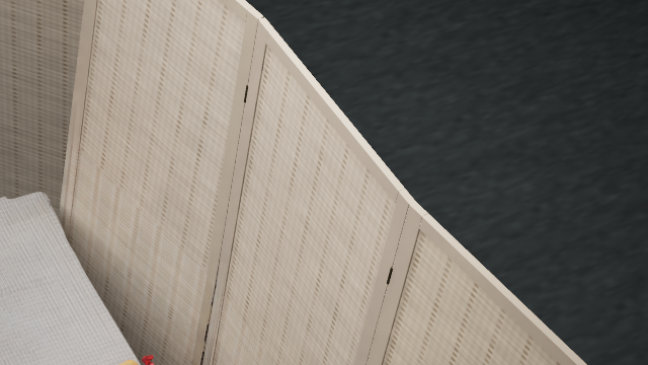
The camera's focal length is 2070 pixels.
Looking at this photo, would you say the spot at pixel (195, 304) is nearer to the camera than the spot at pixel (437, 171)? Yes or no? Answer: yes
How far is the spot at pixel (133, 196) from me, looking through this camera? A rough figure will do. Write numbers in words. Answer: four hundred fifty-three centimetres
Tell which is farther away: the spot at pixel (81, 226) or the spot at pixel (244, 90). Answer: the spot at pixel (81, 226)
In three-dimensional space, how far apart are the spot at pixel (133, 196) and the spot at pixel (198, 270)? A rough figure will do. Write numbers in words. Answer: twenty-two centimetres
